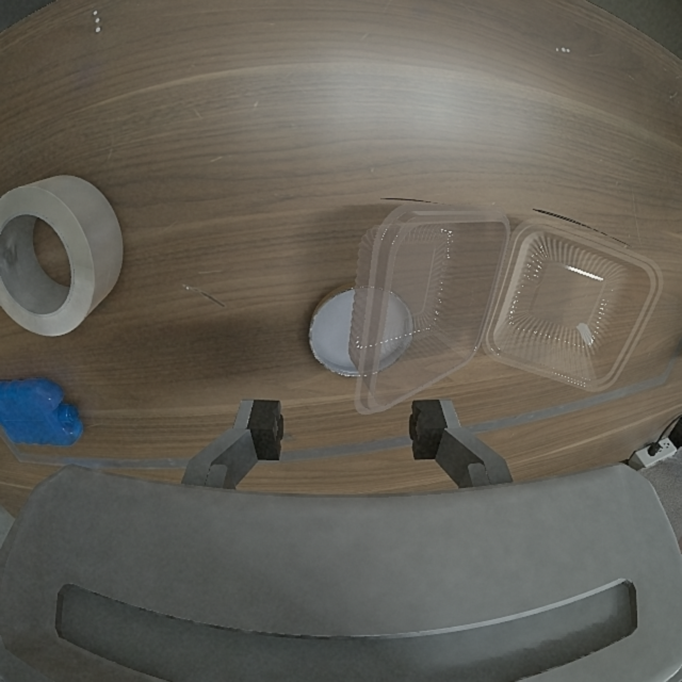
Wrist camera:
- the surface at (x=97, y=526) to the clear clamshell container at pixel (x=412, y=336) straight line: 25 cm
- the surface at (x=111, y=466) to the surface at (x=102, y=519) straight line: 38 cm
- the surface at (x=98, y=153) to the surface at (x=424, y=563) straight line: 30 cm
- the surface at (x=583, y=525) to the surface at (x=289, y=587) straight line: 8 cm
- the surface at (x=583, y=525) range from camera: 7 cm
- depth reading for the clear clamshell container at pixel (x=412, y=336): 28 cm
